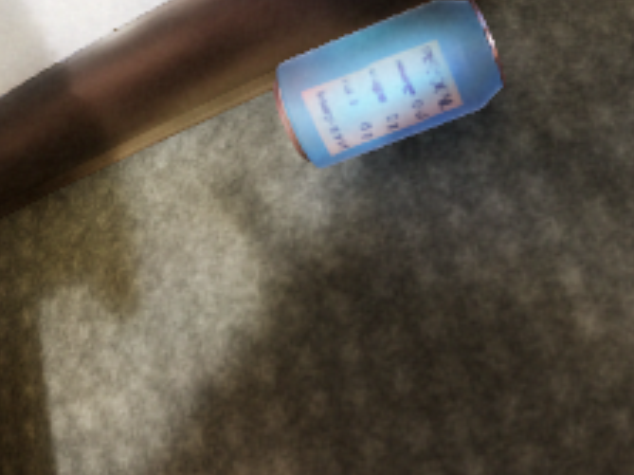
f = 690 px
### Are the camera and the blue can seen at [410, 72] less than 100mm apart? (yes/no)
No.

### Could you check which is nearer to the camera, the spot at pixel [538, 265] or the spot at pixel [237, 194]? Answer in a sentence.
The spot at pixel [538, 265] is nearer.

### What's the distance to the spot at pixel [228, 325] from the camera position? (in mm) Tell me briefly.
Looks like 400mm.

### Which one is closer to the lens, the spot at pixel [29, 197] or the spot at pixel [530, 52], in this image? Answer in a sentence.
The spot at pixel [530, 52] is in front.

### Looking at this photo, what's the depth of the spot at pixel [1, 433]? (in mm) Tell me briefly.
Estimated at 433mm.

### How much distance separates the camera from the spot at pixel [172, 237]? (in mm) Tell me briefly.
Close to 438mm.

